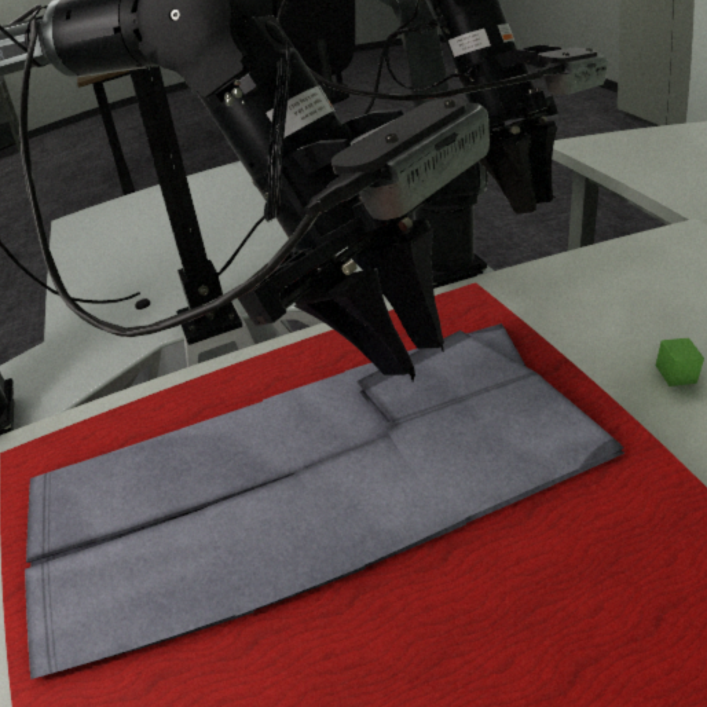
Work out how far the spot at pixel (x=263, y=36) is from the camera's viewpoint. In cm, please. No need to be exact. 29 cm
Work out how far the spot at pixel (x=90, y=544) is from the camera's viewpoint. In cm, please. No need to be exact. 39 cm
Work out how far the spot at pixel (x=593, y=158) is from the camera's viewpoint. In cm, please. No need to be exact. 111 cm
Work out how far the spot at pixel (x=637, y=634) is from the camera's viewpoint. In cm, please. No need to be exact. 31 cm
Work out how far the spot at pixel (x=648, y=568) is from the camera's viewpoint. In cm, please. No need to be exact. 34 cm
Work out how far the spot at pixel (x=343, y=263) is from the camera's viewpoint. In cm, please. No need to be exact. 34 cm
